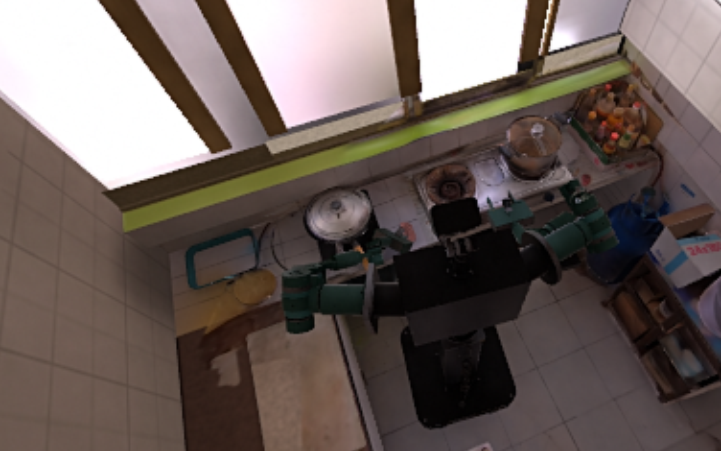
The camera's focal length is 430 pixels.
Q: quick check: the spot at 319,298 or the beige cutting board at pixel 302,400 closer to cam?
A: the spot at 319,298
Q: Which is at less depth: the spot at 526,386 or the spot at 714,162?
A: the spot at 714,162
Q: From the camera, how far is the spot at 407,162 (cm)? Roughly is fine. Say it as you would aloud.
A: two hundred three centimetres
